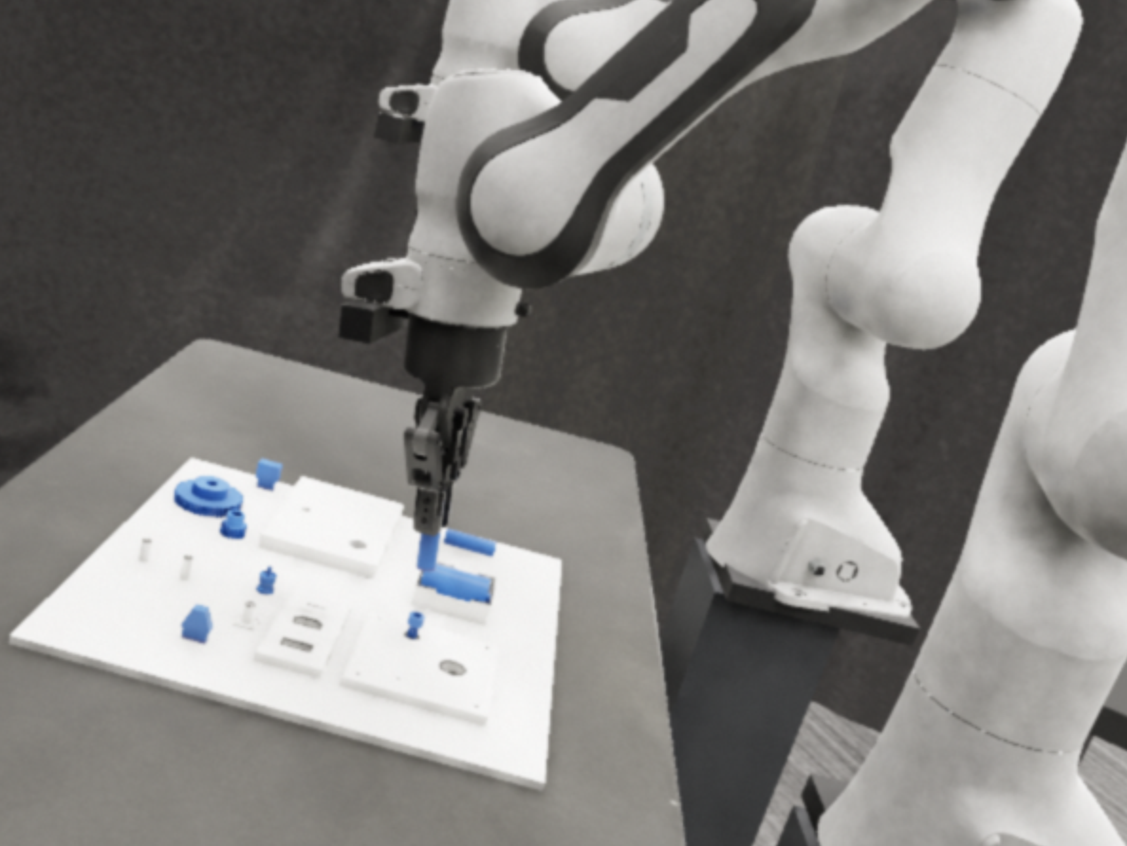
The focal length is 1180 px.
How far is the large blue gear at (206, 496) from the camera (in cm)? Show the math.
Real size ≈ 6.3 cm
Edge pixels: (173, 496), (242, 496)
Apparent size = 242 - 173 = 69 px
Depth = focal length · real size / apparent size = 1180 · 6.3 / 69 = 107.7 cm
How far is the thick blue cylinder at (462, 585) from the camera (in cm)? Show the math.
Real size ≈ 5.7 cm
Edge pixels: (423, 575), (487, 592)
Apparent size = √((487 - 423)² + (592 - 575)²) = 66 px
Depth = focal length · real size / apparent size = 1180 · 5.7 / 66 = 101.9 cm
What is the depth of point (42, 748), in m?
0.72
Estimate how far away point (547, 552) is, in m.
1.20
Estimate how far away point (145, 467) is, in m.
1.14
